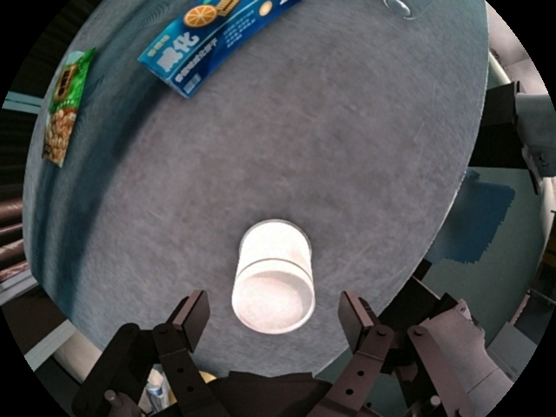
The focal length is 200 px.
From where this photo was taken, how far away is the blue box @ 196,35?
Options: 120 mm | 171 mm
120 mm
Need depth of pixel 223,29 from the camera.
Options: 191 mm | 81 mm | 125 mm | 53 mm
125 mm
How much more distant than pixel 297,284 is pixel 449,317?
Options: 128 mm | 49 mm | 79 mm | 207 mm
79 mm
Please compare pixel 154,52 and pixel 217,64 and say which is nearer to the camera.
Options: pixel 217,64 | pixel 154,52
pixel 154,52
